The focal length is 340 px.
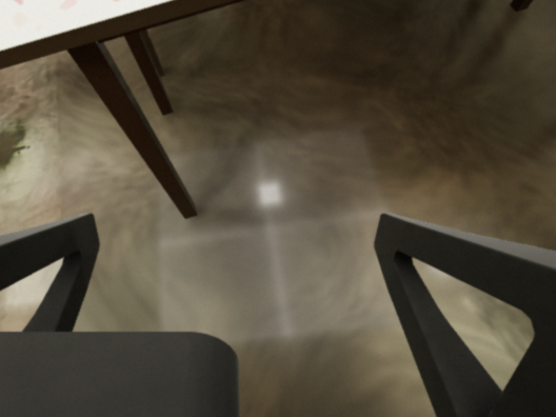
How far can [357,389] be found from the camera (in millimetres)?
854

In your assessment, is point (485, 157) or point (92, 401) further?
point (485, 157)

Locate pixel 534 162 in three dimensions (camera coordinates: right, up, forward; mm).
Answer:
(712, 132, 1082)

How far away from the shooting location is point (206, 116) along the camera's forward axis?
1.153m

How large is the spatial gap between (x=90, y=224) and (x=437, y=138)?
1.161 metres

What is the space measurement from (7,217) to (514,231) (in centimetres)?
148.7

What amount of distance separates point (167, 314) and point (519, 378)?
937 mm

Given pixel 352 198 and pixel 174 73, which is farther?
pixel 174 73

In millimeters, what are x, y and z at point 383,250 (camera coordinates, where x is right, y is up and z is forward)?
(35, -14, 123)

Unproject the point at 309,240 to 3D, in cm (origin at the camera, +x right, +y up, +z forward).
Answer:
(8.0, -8.9, 98.8)

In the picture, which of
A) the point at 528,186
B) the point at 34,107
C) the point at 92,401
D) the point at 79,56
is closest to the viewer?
the point at 92,401

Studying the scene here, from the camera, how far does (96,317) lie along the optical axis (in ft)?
2.948

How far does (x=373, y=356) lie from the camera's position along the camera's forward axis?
88.1 cm

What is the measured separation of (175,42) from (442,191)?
1.080 meters

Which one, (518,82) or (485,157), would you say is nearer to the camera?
(485,157)

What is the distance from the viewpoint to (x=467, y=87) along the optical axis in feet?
3.892

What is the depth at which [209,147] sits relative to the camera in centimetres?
110.4

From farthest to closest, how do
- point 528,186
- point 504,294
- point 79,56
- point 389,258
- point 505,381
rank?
1. point 528,186
2. point 505,381
3. point 79,56
4. point 389,258
5. point 504,294

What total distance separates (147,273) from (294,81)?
0.802 metres

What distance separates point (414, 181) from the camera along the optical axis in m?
1.059

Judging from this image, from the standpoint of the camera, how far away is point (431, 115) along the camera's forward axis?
1147 millimetres

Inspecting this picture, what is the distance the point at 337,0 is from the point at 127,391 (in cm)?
157.9

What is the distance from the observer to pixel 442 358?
0.099m
